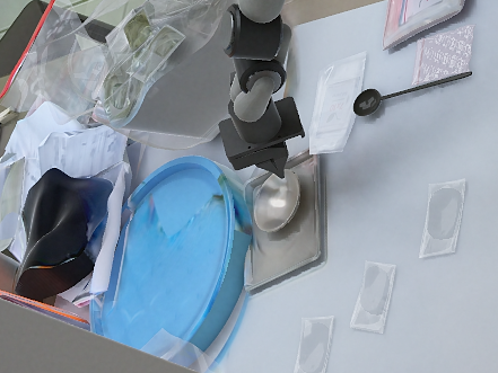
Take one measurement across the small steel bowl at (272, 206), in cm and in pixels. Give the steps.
True size ≈ 8.9 cm
Opposite edges: (262, 230), (292, 171)
Size in the image = √((292 − 262)² + (230 − 171)²) = 66 px
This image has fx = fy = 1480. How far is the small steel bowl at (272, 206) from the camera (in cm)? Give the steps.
Depth = focal length × true size / size in the image = 1480 × 8.9 / 66 = 199.6 cm
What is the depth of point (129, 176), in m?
2.293
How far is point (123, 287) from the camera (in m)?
2.190
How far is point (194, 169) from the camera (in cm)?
216.6
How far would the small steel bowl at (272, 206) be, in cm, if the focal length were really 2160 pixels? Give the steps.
Depth = focal length × true size / size in the image = 2160 × 8.9 / 66 = 291.3 cm
